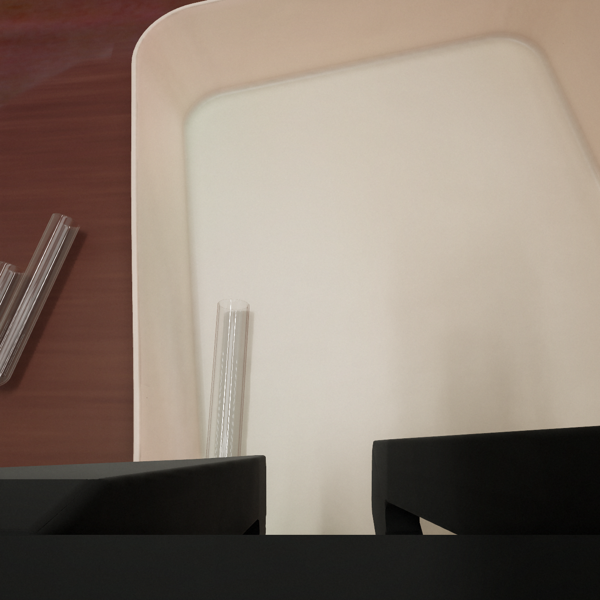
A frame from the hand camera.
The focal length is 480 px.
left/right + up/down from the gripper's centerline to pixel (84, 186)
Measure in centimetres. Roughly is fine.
10 to the left; 8 up
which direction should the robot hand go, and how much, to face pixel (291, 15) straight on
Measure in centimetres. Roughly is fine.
1 to the left; 15 up
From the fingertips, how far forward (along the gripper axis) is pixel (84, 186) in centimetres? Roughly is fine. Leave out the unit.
13
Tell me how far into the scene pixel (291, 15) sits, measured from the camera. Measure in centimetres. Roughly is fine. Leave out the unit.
20
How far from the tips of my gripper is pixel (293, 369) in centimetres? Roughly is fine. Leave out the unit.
8
